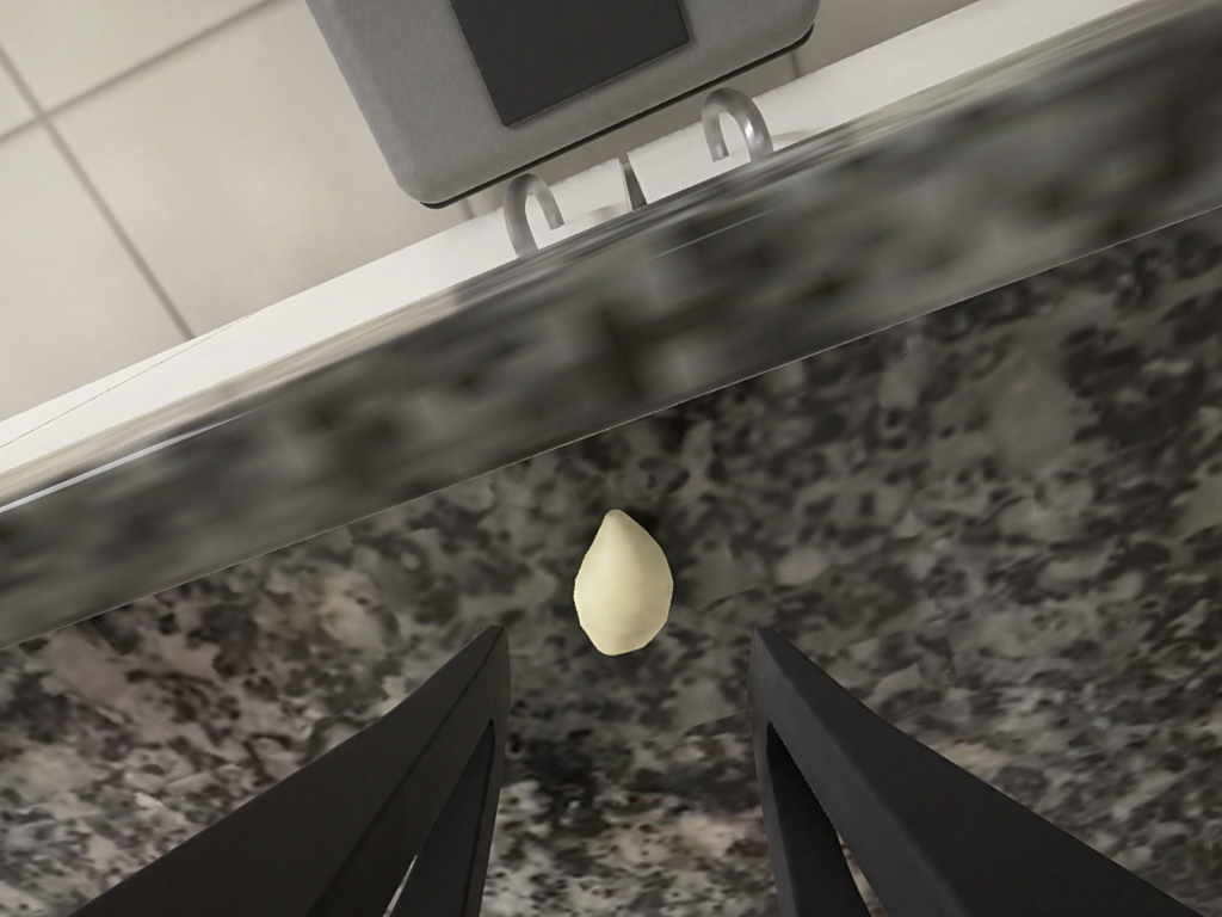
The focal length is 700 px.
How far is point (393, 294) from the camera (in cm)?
37.2
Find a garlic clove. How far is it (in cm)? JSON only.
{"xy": [613, 617], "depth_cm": 12.9}
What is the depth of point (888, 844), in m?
0.060
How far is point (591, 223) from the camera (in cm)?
30.4
